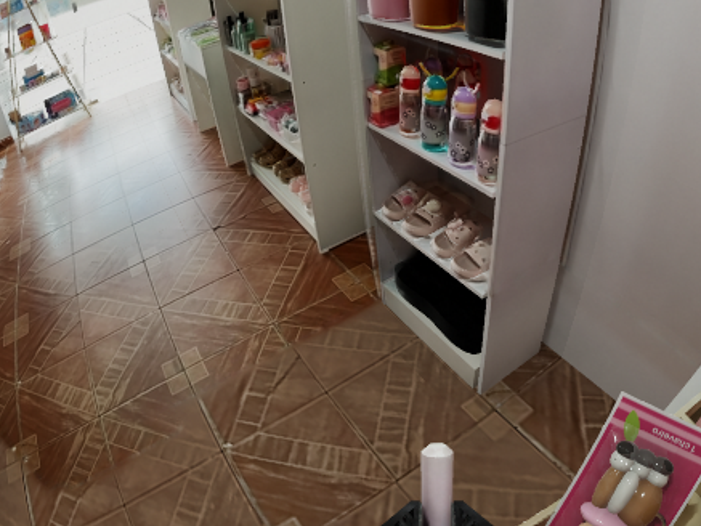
Tell me how far it is between the pink keychain card @ <602, 512> and the surface at <589, 326>. Measure in inches. about 50.0 in
The surface at <448, 323> and the pink keychain card @ <602, 512>: which is further from the camera? the surface at <448, 323>
The surface at <589, 326> farther than the surface at <565, 507> by, in inches? about 42.6 in
Nearer to camera: the surface at <648, 56>, or the surface at <634, 275>? the surface at <648, 56>
Give the depth of the surface at <626, 64> relative to the camera. Measure in inches. about 32.8 in
distance from the surface at <512, 172> to the surface at <648, 56>, in inches? about 15.8 in
The surface at <565, 507> is how far from the surface at <626, 64>, in inches? about 38.4 in
